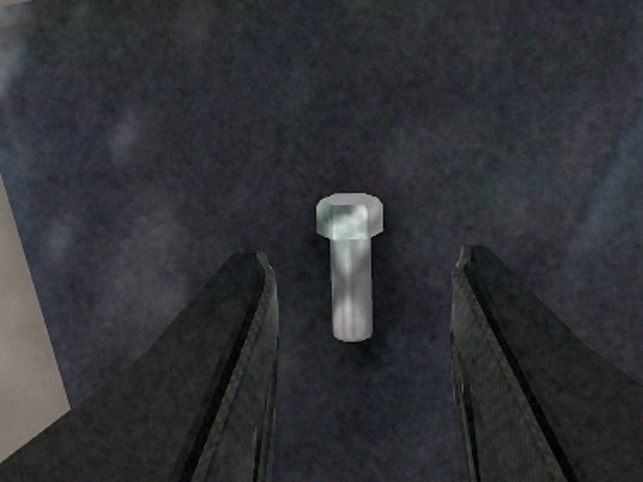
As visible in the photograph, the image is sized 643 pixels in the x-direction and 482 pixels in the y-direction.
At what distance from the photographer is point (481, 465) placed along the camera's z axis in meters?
0.11

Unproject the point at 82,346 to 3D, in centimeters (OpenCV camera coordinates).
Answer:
(-3.7, 1.6, 14.9)

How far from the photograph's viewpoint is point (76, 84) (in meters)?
0.14

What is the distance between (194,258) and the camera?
146 millimetres

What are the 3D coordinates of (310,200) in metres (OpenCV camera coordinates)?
(-0.002, -0.006, 0.144)

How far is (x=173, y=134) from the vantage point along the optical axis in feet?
0.47

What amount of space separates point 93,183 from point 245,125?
0.03 meters

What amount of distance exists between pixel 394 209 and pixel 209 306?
0.05 metres

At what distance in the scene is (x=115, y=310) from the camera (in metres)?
0.15

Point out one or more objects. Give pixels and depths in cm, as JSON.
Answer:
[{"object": "silver bolt", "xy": [346, 209], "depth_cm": 13.5}]

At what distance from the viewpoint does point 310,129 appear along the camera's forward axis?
0.466ft

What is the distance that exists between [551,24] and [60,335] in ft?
0.29

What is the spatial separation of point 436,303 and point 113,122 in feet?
0.18

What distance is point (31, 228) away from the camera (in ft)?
0.48

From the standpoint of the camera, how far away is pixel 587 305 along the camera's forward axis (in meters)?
0.15
